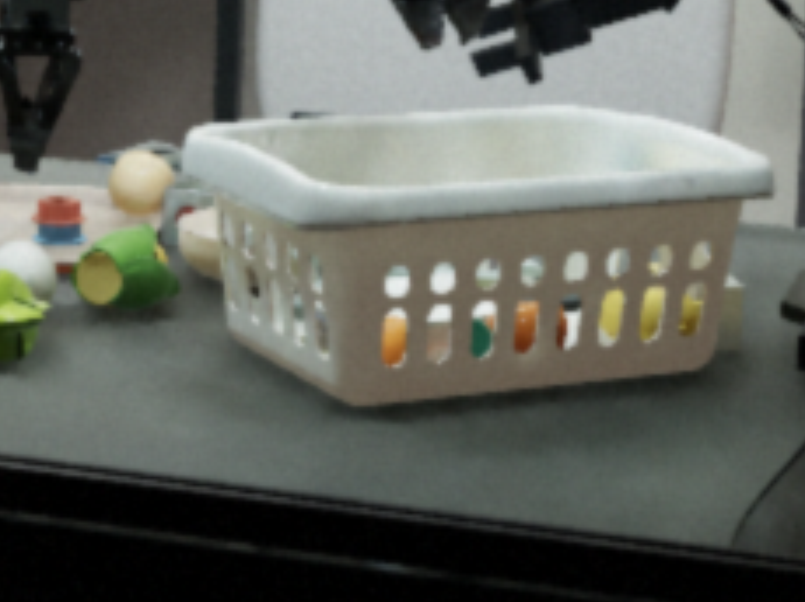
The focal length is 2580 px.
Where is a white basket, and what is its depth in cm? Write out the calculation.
Position in the image: (302, 190)
Endpoints: (220, 267), (734, 241)
Size in pixels = √((734 - 220)² + (267 - 241)²) = 515 px
Physical size ≈ 26.8 cm
Depth = focal length × physical size / size in pixels = 2580 × 26.8 / 515 = 134.3 cm
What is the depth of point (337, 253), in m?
1.251
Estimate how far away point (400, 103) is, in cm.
244.6
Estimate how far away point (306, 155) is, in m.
1.414
